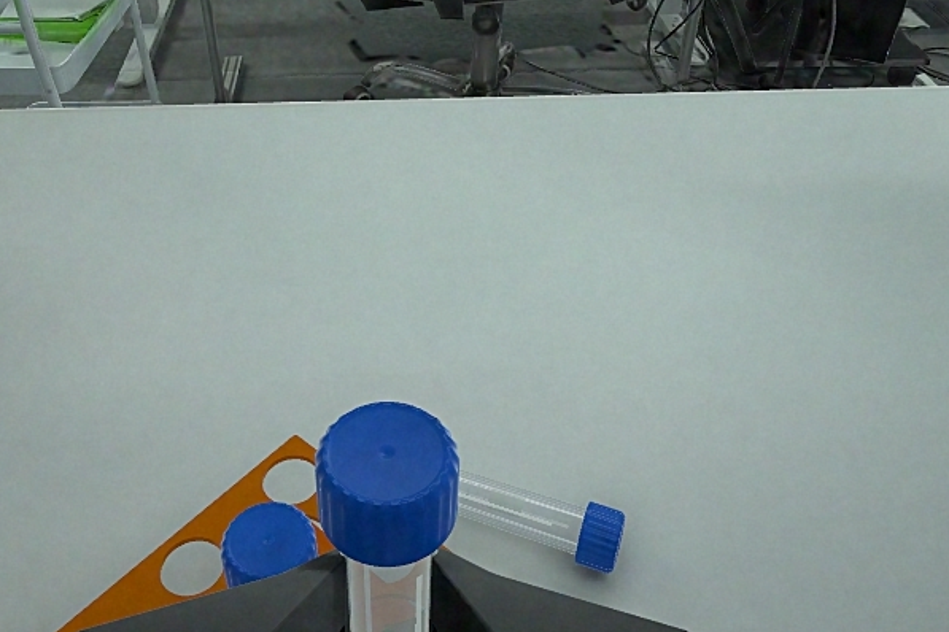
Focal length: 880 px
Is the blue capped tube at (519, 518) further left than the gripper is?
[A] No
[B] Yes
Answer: [A] No
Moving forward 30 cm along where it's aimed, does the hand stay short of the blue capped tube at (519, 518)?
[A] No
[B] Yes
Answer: [A] No
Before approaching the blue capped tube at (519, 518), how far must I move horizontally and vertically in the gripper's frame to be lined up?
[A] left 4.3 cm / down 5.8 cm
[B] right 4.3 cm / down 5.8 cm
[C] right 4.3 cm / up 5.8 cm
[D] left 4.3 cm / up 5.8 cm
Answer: [B] right 4.3 cm / down 5.8 cm
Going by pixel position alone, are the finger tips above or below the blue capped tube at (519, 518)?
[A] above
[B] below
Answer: [B] below
